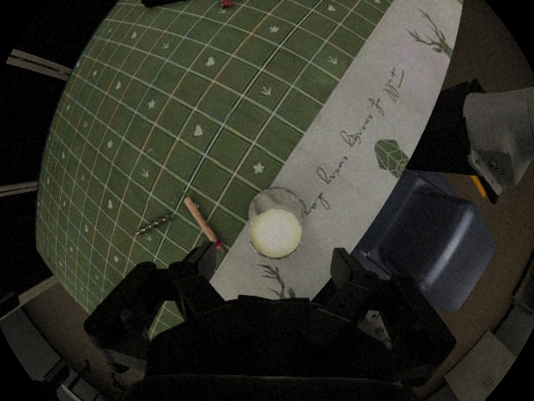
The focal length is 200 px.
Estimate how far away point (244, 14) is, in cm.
22.3
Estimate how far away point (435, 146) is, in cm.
32.4
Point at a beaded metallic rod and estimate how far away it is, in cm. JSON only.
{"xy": [150, 225], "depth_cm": 27.8}
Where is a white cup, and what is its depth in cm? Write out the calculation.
Pixel: (267, 225)
Opposite edges: (249, 223), (301, 223)
Apparent size = 301 − 249 = 52 px
Actual size ≈ 4.8 cm
Depth = focal length × actual size / apparent size = 200 × 4.8 / 52 = 18.5 cm
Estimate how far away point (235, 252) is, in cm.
28.5
